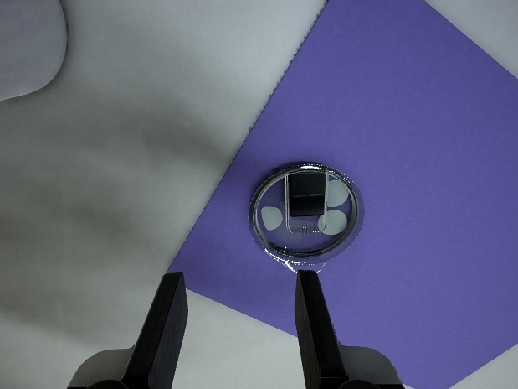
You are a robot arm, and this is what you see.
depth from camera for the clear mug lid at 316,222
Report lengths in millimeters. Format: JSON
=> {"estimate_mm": 222}
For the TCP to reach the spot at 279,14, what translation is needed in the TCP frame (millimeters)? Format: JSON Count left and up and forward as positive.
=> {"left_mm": -20, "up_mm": 93, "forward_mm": 119}
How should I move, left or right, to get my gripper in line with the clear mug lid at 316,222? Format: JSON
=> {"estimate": "right"}
